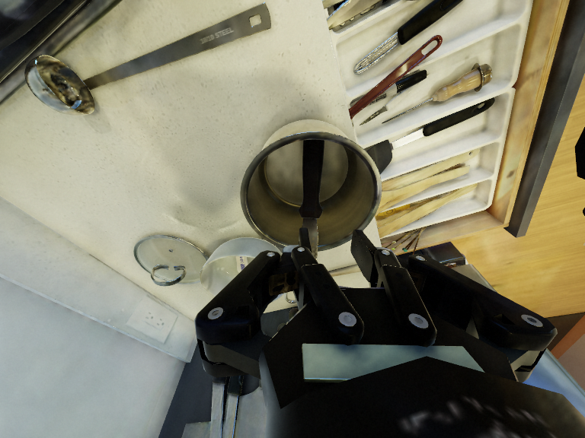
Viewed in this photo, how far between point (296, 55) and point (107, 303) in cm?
63.3

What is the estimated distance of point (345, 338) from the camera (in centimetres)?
6.5

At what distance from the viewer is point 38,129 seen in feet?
0.972

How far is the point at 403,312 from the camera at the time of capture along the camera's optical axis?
73 mm

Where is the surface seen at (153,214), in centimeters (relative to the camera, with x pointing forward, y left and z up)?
(39.2, 27.5, 0.8)

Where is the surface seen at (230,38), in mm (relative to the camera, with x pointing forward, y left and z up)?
(230, 72, 210)

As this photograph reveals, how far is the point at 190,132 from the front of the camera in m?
0.297

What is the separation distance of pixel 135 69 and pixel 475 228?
75.0 centimetres

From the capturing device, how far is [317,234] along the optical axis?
291mm

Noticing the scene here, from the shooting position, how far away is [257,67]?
0.814ft

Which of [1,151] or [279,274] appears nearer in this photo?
[279,274]

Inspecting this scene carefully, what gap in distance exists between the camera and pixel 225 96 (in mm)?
268

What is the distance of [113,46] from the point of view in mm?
237

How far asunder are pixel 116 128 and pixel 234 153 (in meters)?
0.172

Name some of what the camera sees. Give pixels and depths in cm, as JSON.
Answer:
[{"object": "steel ladle", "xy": [49, 85], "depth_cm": 24.2}, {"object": "utensil tray", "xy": [490, 137], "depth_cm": 41.4}, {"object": "pot lid", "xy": [172, 265], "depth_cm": 45.0}, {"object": "black handled utensil", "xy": [428, 13], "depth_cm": 31.2}]

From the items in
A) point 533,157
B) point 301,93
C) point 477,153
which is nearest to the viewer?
point 301,93

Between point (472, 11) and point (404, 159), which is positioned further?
point (404, 159)

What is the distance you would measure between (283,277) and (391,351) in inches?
2.55
